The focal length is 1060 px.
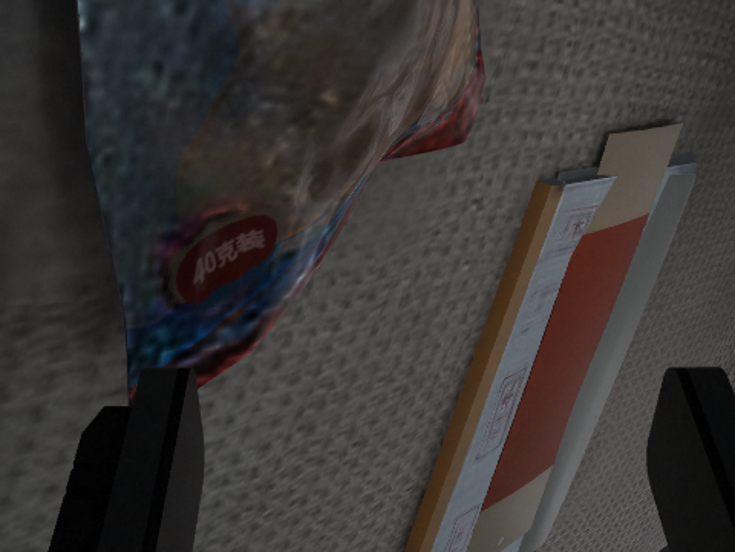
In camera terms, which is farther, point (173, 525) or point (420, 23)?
point (420, 23)

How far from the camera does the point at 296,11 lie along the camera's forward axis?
6.73 inches

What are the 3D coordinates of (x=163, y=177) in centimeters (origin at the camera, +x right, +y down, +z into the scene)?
(-3.6, -1.7, 18.4)

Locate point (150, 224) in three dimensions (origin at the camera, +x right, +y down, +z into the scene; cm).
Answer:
(-3.8, -0.9, 18.7)

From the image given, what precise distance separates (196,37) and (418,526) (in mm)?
284

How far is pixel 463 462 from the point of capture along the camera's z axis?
1.339 ft

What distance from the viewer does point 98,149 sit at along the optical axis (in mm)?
174

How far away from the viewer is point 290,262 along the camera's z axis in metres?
0.223

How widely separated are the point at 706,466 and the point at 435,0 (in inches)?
4.13

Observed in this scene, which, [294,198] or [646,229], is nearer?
[294,198]

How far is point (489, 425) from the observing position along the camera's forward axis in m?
0.414

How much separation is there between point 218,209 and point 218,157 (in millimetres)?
12

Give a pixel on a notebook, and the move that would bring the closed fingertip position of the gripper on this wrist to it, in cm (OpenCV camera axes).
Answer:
(461, 454), offset (2.7, 4.8, 25.2)

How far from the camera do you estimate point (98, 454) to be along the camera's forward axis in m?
0.136

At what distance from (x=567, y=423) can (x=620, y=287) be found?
0.234 feet

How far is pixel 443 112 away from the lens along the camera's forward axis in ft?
0.809

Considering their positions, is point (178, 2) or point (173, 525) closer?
point (173, 525)

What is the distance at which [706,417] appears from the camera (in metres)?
0.137
